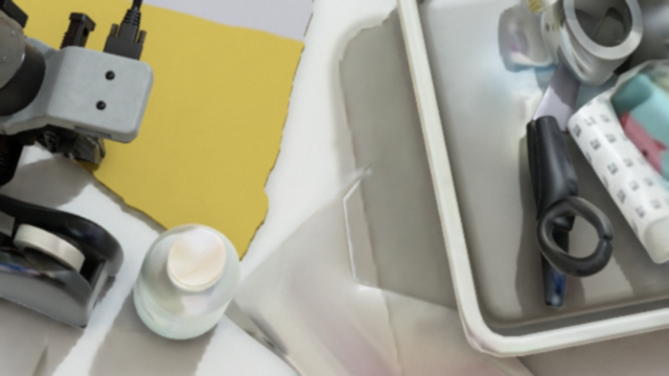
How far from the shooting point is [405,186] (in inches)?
59.42

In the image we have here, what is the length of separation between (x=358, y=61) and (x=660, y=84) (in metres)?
0.208

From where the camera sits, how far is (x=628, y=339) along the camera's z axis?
1508 mm

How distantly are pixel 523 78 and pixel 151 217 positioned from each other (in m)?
0.267

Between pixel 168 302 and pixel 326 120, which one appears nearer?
pixel 168 302

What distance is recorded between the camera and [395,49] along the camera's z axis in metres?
1.533

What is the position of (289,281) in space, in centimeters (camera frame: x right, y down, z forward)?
(-3.0, 6.2, 147.5)

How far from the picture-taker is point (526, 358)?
149.3cm

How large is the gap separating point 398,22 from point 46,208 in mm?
293

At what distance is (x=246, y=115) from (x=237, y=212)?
0.067 metres

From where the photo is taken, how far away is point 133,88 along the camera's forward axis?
1.348 meters

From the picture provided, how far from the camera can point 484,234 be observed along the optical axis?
4.844ft

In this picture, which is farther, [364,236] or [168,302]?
[364,236]

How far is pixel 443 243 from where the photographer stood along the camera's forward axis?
4.933 feet

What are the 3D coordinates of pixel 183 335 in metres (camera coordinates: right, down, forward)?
(-0.097, 0.095, 1.444)

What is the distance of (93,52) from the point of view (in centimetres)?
135.5
